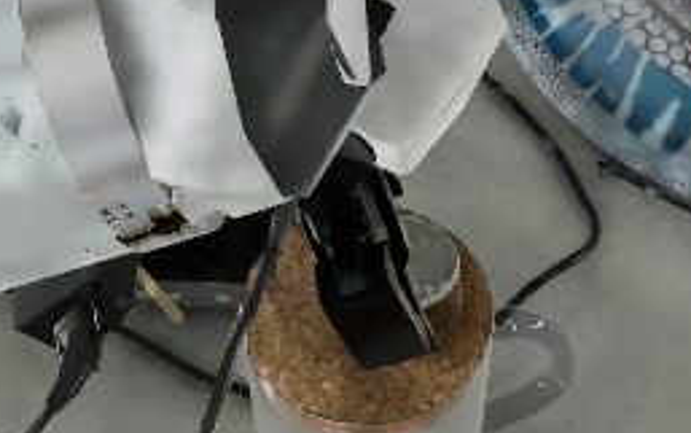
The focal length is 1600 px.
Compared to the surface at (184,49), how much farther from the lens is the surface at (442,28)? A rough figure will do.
12 centimeters
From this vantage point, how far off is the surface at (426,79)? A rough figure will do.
49 centimeters
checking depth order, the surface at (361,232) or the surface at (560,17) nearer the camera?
the surface at (361,232)
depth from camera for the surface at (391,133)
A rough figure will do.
48 centimeters
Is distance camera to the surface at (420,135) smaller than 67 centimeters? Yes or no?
yes
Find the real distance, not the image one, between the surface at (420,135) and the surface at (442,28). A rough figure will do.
4 centimeters
